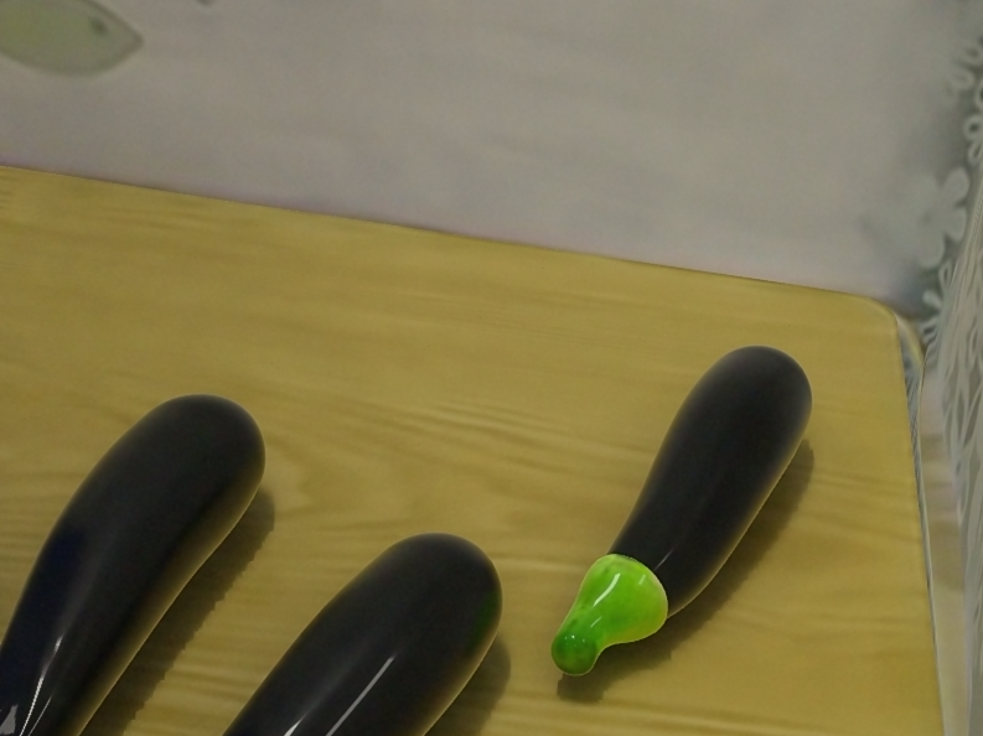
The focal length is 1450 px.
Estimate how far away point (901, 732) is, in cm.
40.7
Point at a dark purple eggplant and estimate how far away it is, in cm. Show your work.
Pixel: (670, 560)
Opposite edges: (639, 491), (734, 548)
Apparent span = √((734 − 639)² + (548 − 491)²) = 111 px
True span ≈ 3.4 cm
Distance from the camera = focal length × true span ÷ apparent span = 1450 × 3.4 ÷ 111 = 44.4 cm
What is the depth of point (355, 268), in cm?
59.5
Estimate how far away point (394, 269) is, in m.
0.598
